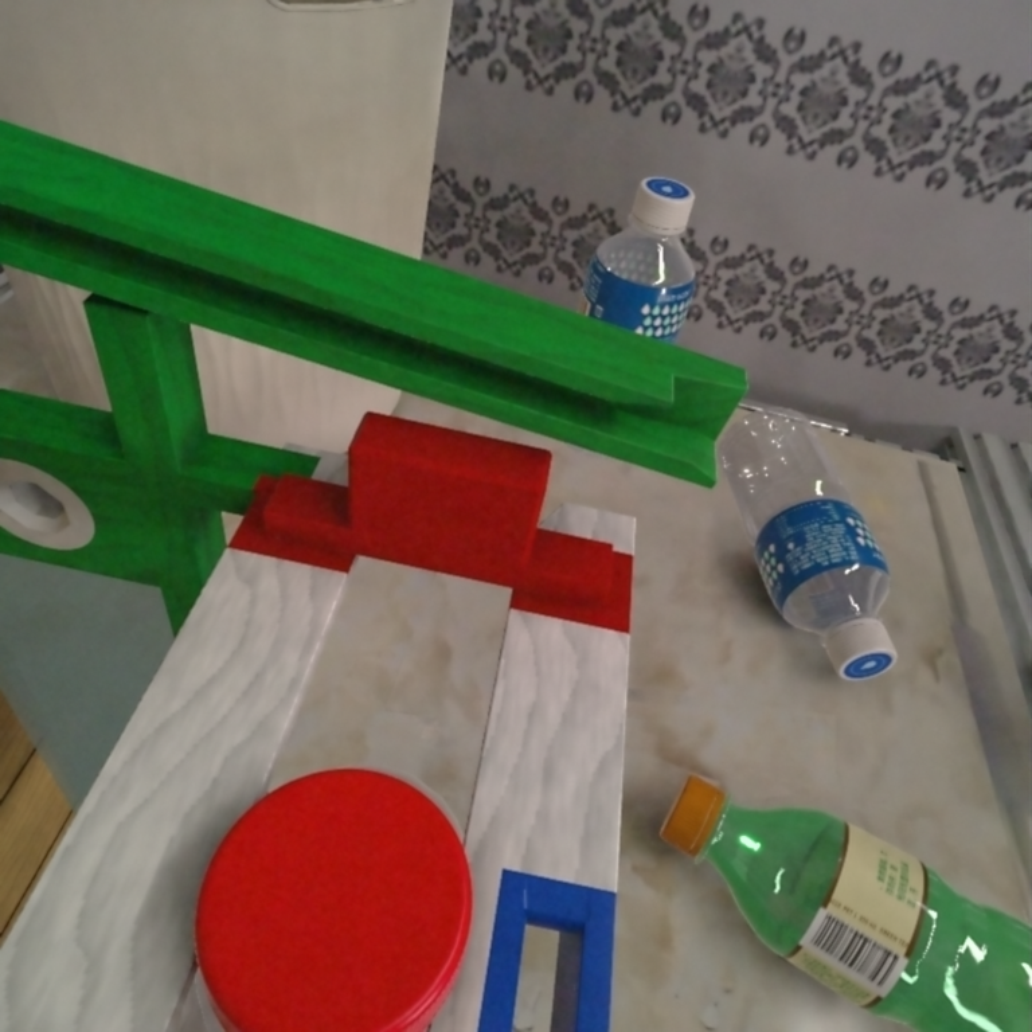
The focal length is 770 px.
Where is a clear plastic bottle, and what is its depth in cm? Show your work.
Location: (766, 465)
Edges: (754, 551), (851, 502)
Size in pixels = √((851 - 754)² + (551 - 502)²) = 109 px
True size ≈ 5.9 cm
Depth = focal length × true size / size in pixels = 770 × 5.9 / 109 = 41.7 cm
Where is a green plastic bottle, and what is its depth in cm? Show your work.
Location: (946, 964)
Edges: (829, 987), (907, 853)
Size in pixels = √((907 - 829)² + (987 - 853)²) = 155 px
True size ≈ 5.8 cm
Depth = focal length × true size / size in pixels = 770 × 5.8 / 155 = 28.8 cm
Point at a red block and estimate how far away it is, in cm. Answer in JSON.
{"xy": [462, 499], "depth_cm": 11.7}
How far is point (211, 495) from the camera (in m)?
0.14
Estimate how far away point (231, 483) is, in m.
0.14
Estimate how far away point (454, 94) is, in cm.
53.0
